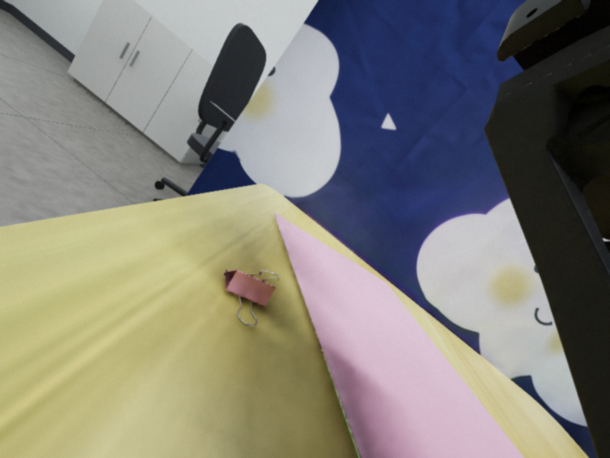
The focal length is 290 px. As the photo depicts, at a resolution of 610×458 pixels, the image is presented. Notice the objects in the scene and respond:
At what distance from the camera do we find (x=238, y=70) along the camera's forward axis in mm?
1641

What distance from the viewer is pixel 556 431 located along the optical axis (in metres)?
0.397

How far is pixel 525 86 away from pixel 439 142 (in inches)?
15.54

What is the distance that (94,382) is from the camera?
78 millimetres

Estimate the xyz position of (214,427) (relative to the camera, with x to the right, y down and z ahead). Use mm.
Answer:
(-28, 62, 90)

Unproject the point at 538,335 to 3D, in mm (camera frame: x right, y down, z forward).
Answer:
(379, 172, 465)

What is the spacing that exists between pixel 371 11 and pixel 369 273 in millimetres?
367

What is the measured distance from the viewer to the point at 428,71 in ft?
1.337

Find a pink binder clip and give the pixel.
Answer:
(237, 278)

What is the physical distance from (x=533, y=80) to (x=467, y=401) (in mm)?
271

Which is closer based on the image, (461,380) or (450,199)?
(461,380)

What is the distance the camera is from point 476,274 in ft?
1.480

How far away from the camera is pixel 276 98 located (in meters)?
0.440

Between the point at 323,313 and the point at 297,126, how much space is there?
0.328 meters

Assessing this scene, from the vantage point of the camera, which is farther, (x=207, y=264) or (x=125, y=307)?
(x=207, y=264)

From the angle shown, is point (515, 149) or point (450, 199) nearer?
point (515, 149)

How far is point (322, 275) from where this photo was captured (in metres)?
0.263

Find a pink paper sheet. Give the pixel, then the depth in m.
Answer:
(401, 419), 0.156 m

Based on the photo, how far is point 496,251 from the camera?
0.438 meters
